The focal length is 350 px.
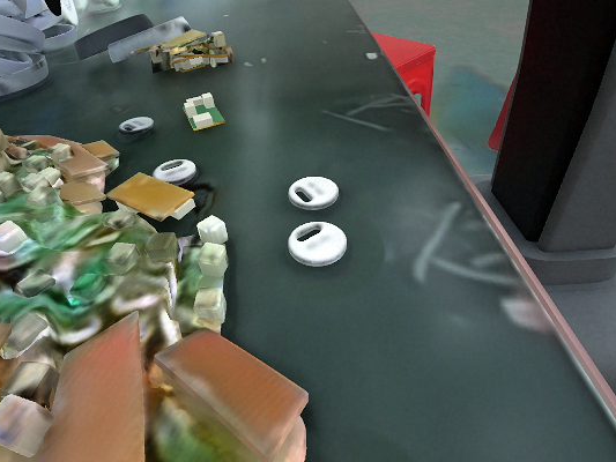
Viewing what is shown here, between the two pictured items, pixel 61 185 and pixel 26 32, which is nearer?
pixel 61 185

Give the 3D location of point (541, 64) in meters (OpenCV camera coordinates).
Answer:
(0.329, -0.238, 0.518)

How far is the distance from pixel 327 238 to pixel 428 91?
122.2cm

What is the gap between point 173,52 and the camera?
0.205 m

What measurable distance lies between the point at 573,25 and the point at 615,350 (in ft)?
1.576

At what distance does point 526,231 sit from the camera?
24.85 inches

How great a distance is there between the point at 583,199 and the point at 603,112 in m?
0.140

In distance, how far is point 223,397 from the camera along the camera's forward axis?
63mm

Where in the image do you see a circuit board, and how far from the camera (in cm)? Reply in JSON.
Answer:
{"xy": [86, 424], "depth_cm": 5.4}

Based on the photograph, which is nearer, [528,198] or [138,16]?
[138,16]

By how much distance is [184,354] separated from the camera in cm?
7.0

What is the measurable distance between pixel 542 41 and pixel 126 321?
63.2 cm

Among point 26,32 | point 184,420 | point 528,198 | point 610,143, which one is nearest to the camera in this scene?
point 184,420

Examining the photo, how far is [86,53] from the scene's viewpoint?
23.6 cm

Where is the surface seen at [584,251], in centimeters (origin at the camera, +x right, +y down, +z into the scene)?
(45.8, 3.4, 61.3)

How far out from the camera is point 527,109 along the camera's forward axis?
57.0 centimetres

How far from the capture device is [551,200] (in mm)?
568

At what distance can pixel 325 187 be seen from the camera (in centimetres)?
12.2

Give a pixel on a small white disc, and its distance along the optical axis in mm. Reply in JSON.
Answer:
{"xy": [332, 236], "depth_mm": 104}
